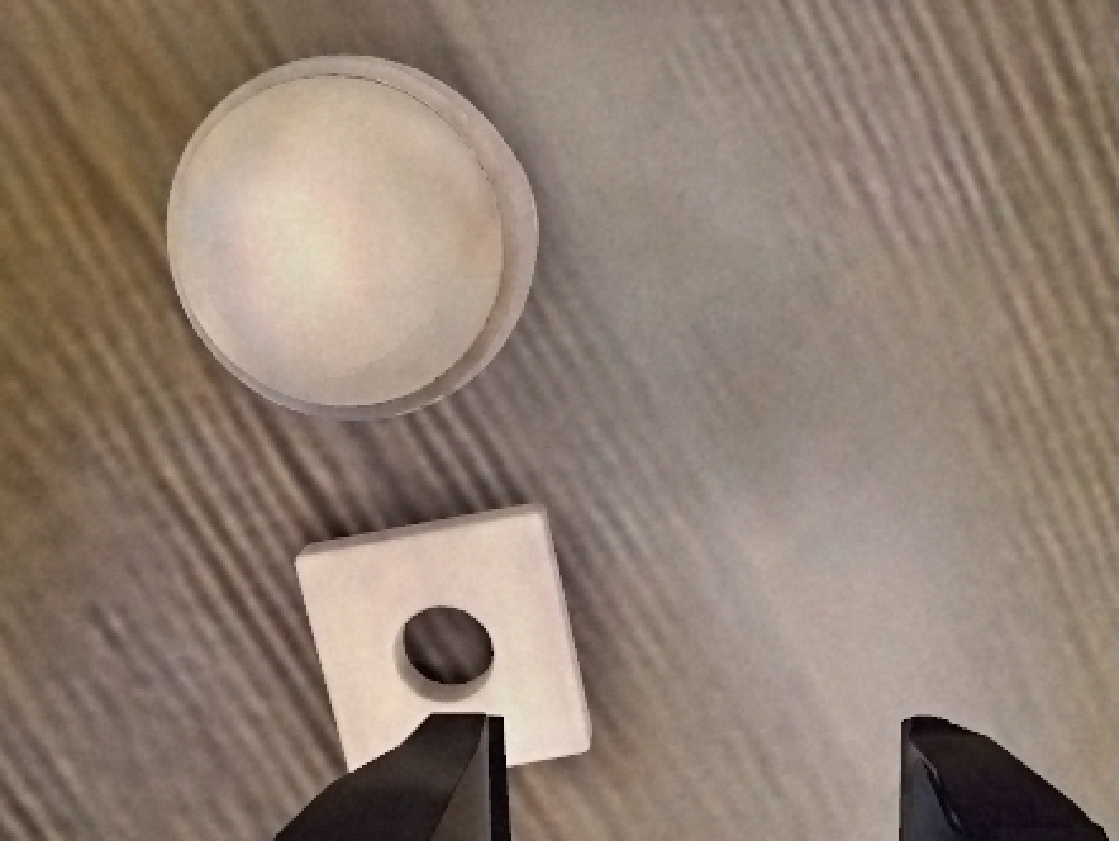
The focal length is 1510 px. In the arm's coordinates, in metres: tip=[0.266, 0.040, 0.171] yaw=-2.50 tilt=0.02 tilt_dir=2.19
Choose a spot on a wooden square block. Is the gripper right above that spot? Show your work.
Wooden square block: at (550, 715)
Spot straight below the gripper: (683, 626)
Error right in the image ~ -0.023 m
Error up in the image ~ -0.014 m
Image right, in the arm's axes = (cos(yaw), sin(yaw)) = (cos(-2.50), sin(-2.50)) = (-0.801, -0.598)
Image up, in the arm's axes = (-sin(yaw), cos(yaw)) = (0.598, -0.801)
Move = error right * image right + error up * image up = -0.023 * (-0.801, -0.598) + (-0.014) * (0.598, -0.801) = (0.010, 0.025) m
Goal = tip + move = (0.266, 0.040) + (0.010, 0.025) = (0.276, 0.065) m
Length of the move = sqrt(0.010**2 + 0.025**2) = 0.027 m
Lined up (within 0.02 m)? 0.027 >= 0.02, so no
